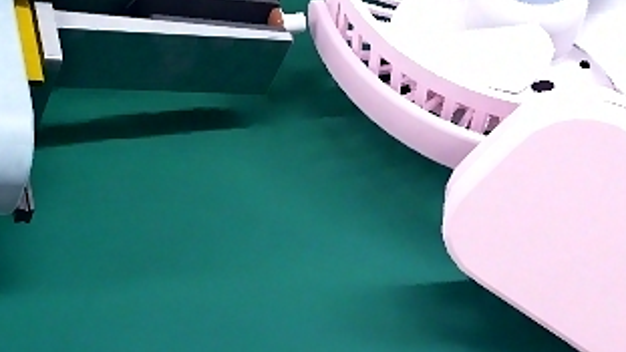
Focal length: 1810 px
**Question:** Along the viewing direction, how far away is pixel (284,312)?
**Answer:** Looks like 24.7 inches.

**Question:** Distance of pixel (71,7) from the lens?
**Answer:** Estimated at 25.1 inches.

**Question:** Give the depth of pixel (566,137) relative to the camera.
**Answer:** Looks like 22.3 inches.

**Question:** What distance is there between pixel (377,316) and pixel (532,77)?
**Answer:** It's about 3.9 inches.

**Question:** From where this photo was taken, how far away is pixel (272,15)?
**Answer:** It's roughly 25.8 inches from the lens.

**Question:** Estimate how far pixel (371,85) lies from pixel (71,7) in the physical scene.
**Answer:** Somewhere around 4.3 inches.

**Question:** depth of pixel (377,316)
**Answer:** Roughly 24.9 inches from the viewpoint.

